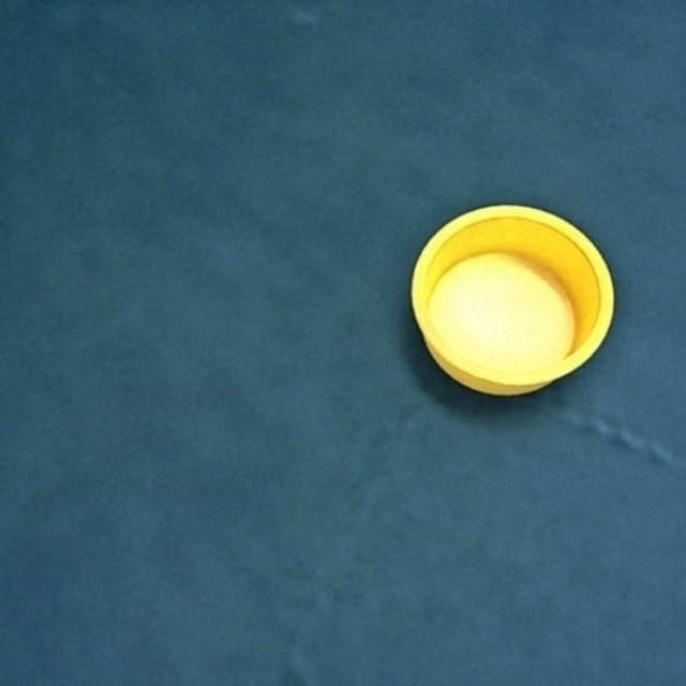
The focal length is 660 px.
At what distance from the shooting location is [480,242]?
176 mm

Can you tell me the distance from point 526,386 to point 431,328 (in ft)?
0.087

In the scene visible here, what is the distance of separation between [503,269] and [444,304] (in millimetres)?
19

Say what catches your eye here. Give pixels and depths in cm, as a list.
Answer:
- small yellow cup [501,295]: 17.7 cm

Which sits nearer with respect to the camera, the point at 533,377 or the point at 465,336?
the point at 533,377

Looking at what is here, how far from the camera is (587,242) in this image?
161 millimetres

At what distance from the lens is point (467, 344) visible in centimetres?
17.2

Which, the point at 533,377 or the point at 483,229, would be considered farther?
the point at 483,229

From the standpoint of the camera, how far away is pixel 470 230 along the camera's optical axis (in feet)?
0.556

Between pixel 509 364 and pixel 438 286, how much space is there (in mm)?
28

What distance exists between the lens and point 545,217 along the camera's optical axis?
0.540ft

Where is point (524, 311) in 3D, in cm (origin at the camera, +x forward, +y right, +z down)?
(17.5, 4.8, -0.8)

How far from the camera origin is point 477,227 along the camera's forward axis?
6.66 inches

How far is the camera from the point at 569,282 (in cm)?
17.3

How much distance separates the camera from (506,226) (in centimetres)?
17.0

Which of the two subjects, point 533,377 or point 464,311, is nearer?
point 533,377

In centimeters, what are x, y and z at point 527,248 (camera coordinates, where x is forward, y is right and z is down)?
(17.6, 4.9, -2.5)

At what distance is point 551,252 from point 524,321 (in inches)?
0.75
